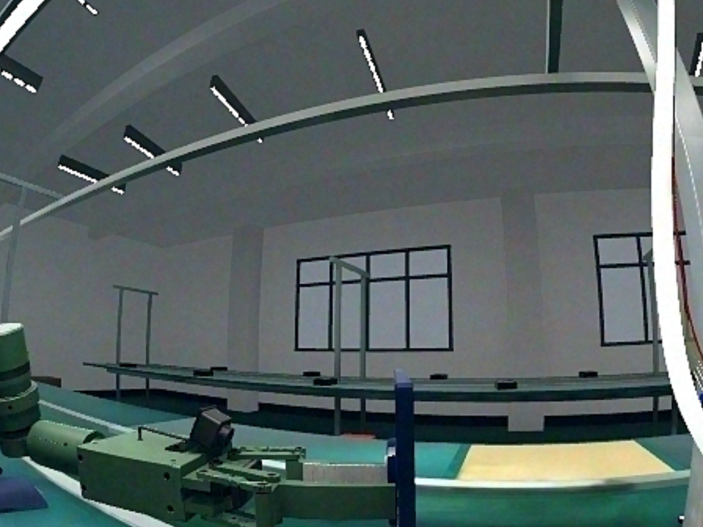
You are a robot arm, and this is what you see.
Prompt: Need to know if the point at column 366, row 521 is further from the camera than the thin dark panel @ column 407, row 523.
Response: yep

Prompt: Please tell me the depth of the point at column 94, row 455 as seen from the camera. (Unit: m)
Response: 0.22 metres from the camera.

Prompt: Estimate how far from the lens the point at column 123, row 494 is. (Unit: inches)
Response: It's about 8 inches away.

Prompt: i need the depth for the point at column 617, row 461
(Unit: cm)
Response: It's 65 centimetres away.

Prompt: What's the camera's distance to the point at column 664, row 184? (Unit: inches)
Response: Looks like 8 inches.

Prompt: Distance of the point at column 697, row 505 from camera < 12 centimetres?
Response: nope

